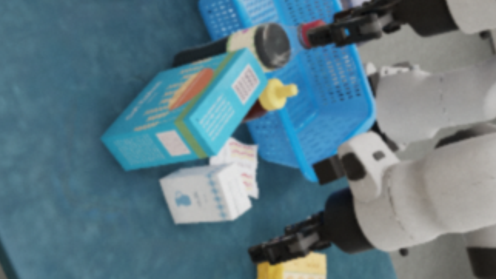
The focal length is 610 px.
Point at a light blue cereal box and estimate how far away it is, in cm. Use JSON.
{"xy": [191, 104], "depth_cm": 67.8}
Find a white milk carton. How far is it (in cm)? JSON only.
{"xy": [199, 198], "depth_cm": 77.7}
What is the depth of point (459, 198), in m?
0.572
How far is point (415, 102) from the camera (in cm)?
121.7
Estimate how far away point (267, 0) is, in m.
1.051
